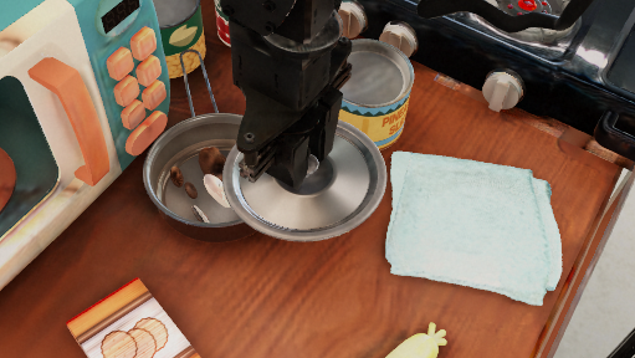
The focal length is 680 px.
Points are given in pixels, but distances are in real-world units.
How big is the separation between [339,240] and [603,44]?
0.881 ft

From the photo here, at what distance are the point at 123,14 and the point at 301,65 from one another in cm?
13.6

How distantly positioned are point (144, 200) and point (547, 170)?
0.29 meters

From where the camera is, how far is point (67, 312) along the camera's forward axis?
0.42 meters

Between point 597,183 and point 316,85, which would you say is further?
point 597,183

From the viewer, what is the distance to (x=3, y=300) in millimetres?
424

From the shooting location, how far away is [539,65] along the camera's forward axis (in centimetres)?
51.4

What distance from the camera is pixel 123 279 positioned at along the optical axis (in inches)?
17.18

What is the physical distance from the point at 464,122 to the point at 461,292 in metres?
0.15

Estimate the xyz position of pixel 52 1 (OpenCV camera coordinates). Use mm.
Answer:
(-140, -94, 365)

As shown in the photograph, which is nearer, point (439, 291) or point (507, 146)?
point (439, 291)

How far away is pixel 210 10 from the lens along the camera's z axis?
1.969 ft

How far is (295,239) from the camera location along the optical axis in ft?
1.27

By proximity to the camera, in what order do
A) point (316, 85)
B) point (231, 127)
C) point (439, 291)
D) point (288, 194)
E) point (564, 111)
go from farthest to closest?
point (564, 111)
point (231, 127)
point (439, 291)
point (288, 194)
point (316, 85)

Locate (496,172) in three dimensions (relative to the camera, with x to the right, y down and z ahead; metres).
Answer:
(0.131, -0.005, 0.494)

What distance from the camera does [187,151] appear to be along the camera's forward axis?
0.50 m

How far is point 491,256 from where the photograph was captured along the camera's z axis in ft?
1.48
